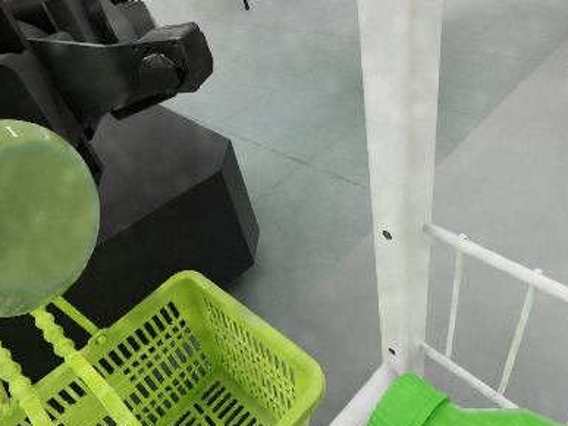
Prompt: From where this photo was taken, how far away is the surface at 97,354?
Response: 48.6 cm.

Prompt: Say the depth of the surface at 119,174.
Response: 64.4 cm.

Prompt: What is the Euclidean distance between the surface at 97,354 and the surface at 46,74?
Response: 38.6 cm.

Prompt: More than 200 cm between the camera and the surface at 558,59?
Response: No.

Prompt: Please compute the straight-line distance between the surface at 119,174 and the surface at 558,59.
Response: 127.3 cm.

Prompt: depth from camera for the surface at 46,74
Response: 19.1 cm.

Prompt: The surface at 261,247 is how far from the camera?
Response: 81.3 cm.

